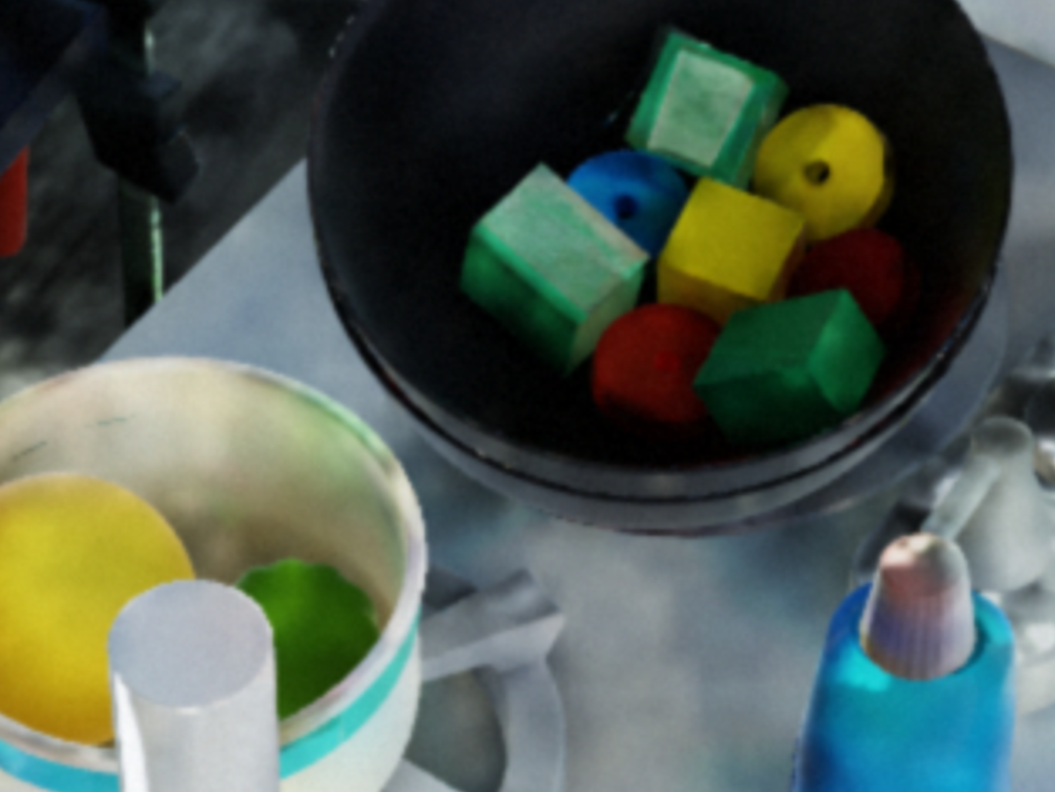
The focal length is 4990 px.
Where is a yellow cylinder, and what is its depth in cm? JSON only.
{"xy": [827, 146], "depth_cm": 125.7}
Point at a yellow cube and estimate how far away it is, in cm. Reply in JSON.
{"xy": [709, 257], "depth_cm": 124.3}
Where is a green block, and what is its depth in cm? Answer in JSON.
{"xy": [706, 136], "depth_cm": 125.3}
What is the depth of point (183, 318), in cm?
131.9
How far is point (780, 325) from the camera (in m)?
1.223
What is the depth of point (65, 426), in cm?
120.2
